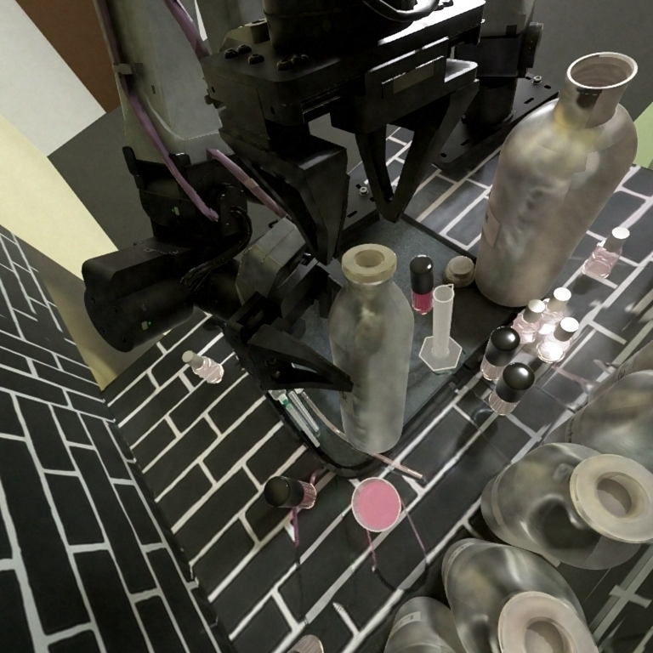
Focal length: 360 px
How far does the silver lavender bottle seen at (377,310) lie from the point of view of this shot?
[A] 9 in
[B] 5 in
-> [A] 9 in
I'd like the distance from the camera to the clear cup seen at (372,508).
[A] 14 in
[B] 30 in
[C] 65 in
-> [A] 14 in
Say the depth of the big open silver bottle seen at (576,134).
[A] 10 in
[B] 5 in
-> [A] 10 in
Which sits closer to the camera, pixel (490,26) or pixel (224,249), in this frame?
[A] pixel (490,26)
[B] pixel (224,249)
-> [B] pixel (224,249)
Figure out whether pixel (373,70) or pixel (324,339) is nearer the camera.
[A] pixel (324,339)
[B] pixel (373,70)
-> [B] pixel (373,70)
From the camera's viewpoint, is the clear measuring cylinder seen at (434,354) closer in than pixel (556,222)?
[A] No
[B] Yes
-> [A] No
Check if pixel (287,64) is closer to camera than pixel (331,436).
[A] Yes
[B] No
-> [A] Yes
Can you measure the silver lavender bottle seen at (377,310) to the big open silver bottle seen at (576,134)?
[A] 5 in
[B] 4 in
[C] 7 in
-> [C] 7 in
